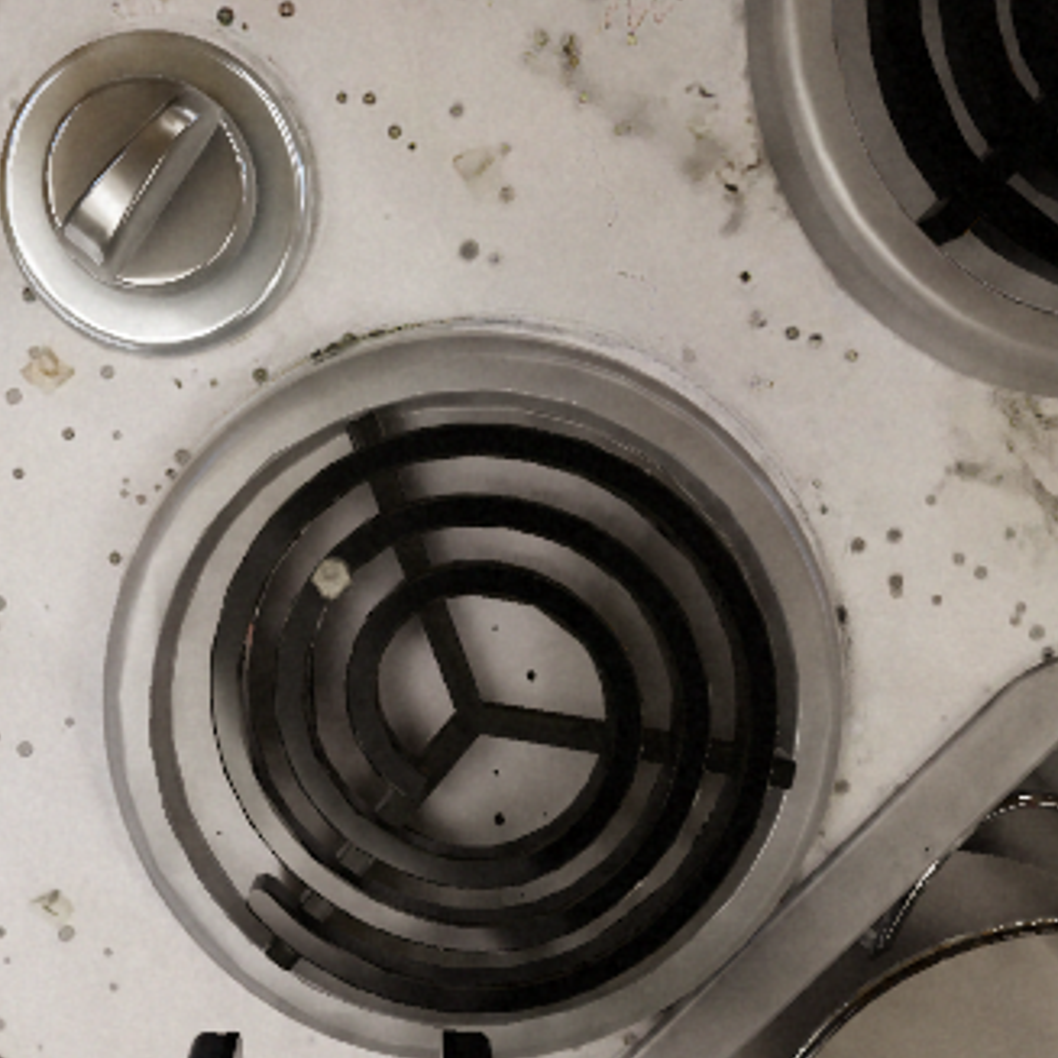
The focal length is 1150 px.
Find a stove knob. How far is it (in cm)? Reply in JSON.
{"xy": [114, 192], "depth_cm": 18.0}
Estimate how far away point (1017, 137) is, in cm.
18.3
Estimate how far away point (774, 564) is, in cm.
19.8
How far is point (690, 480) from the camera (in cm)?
19.8
